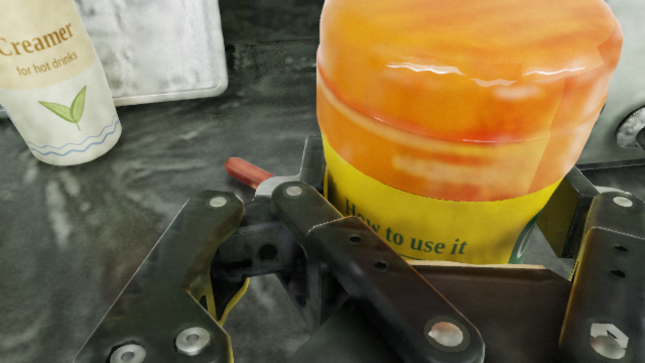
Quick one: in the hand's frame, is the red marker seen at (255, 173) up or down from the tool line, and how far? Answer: 8.9 centimeters down
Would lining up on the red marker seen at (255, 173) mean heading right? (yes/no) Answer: No
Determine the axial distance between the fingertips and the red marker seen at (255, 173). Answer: Approx. 15.2 centimeters
